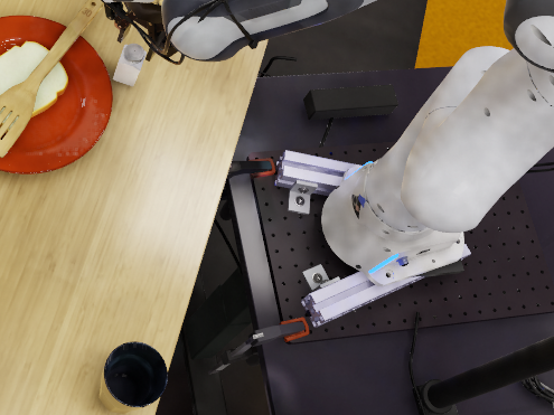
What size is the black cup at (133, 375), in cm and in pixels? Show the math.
Real size ≈ 8.0 cm
Edges: (133, 341), (133, 410)
Size in the image = 410 - 341 = 69 px
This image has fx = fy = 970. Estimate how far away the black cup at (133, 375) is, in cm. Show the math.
Distance = focal length * real size / size in the image = 970 * 8.0 / 69 = 112.5 cm
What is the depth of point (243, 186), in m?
1.534
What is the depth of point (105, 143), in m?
1.423
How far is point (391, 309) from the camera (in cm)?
147.3
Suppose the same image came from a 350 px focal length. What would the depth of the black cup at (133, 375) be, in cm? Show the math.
Distance = focal length * real size / size in the image = 350 * 8.0 / 69 = 40.6 cm
